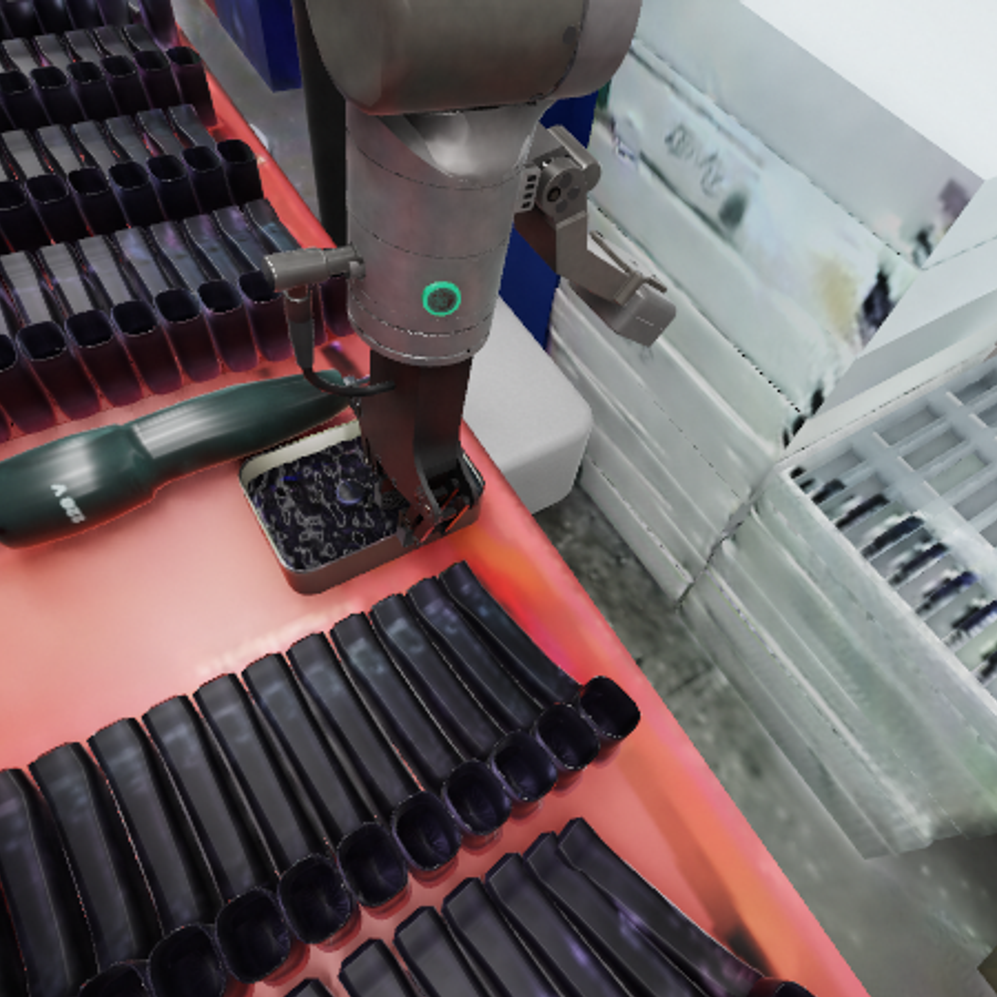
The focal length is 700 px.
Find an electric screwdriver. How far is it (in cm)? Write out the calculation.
Position in the image: (182, 446)
Endpoints: (126, 421), (154, 498)
Span in the image = sqrt((154 - 126)^2 + (498 - 421)^2) = 82 px
Real span ≈ 4.6 cm
Distance from the camera = focal length * real span / span in the image = 700 * 4.6 / 82 = 39.3 cm
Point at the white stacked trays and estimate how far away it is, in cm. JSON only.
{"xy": [772, 435], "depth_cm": 91.5}
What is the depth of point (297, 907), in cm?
31.3
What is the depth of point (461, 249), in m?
0.227
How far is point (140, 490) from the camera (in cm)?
39.6
